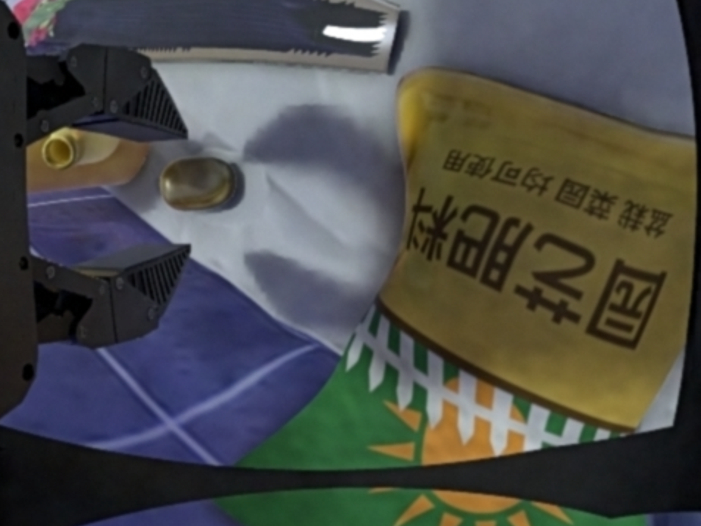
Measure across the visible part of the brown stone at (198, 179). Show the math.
Real size: about 3.1 cm
Edge pixels: (198, 157), (198, 210)
Size in pixels = 210 - 157 = 53 px
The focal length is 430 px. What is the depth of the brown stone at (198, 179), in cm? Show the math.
Distance from the camera = focal length * real size / size in pixels = 430 * 3.1 / 53 = 25.2 cm
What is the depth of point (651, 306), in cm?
10.5
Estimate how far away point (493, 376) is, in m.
0.130
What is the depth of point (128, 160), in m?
0.284
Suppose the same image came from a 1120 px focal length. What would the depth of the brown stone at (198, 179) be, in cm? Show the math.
Distance from the camera = focal length * real size / size in pixels = 1120 * 3.1 / 53 = 65.5 cm
